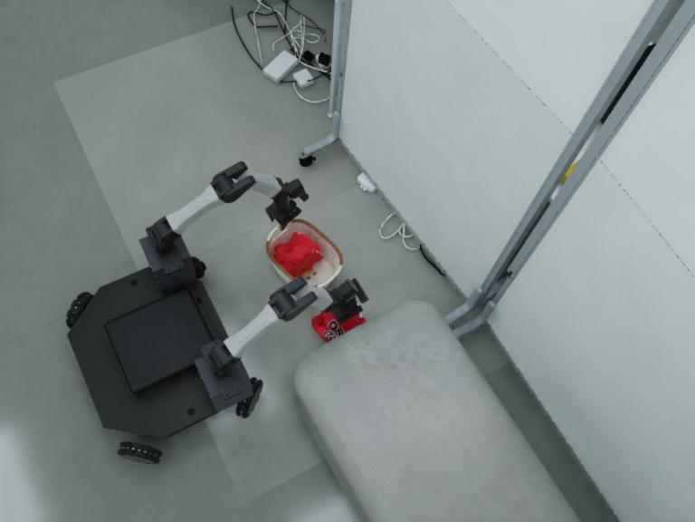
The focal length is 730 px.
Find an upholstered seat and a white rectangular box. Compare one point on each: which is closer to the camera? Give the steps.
Upholstered seat: pixel (455, 432), depth ~ 236.3 cm
White rectangular box: pixel (274, 71), depth ~ 337.7 cm
Compare the depths: 236.3 < 337.7
Answer: upholstered seat
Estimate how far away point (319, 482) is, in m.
2.648
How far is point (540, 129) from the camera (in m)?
1.953
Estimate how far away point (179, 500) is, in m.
2.589
